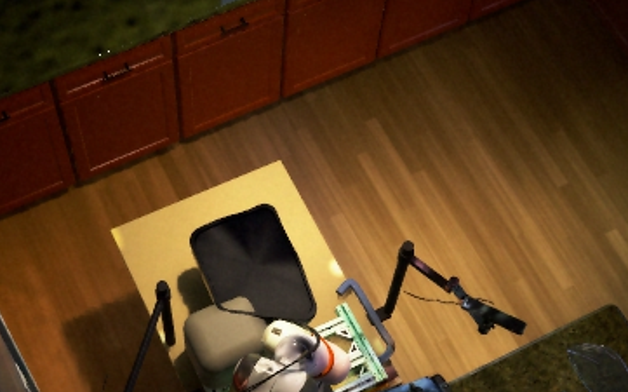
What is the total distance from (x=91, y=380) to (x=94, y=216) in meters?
0.686

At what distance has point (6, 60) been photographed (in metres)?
3.857

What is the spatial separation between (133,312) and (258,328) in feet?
4.077

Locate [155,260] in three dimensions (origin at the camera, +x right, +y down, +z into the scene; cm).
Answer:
(-50.2, 20.4, 365.5)

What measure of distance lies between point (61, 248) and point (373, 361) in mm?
1593

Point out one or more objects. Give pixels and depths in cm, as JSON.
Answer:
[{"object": "transparent container", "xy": [611, 375], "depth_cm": 345.3}, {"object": "black rectangular slab", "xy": [261, 251], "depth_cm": 343.9}]

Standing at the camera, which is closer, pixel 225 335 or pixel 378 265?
pixel 225 335

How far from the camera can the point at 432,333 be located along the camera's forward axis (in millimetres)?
4472

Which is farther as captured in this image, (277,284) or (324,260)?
(324,260)

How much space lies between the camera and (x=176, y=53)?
4145mm

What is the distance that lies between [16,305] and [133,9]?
49.84 inches

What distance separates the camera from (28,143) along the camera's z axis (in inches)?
163.64

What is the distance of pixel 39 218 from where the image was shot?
460.2 cm

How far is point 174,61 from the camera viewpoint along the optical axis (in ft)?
13.812

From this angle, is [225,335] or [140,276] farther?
[140,276]

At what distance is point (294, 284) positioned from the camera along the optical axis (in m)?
3.394

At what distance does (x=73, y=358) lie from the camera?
14.245 feet

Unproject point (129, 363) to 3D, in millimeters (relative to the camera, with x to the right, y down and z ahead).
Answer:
(-698, 632, 4345)
